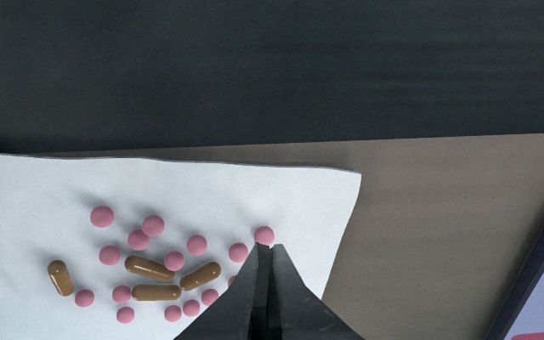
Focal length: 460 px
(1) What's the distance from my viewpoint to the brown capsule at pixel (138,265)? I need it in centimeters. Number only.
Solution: 18.0
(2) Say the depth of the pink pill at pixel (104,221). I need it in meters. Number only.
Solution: 0.159
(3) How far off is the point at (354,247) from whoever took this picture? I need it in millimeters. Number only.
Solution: 193
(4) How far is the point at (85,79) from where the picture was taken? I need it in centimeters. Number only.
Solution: 12.9
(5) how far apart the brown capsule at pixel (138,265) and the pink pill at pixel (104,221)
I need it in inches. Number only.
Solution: 1.1
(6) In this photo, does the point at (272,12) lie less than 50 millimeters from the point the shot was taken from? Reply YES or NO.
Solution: NO
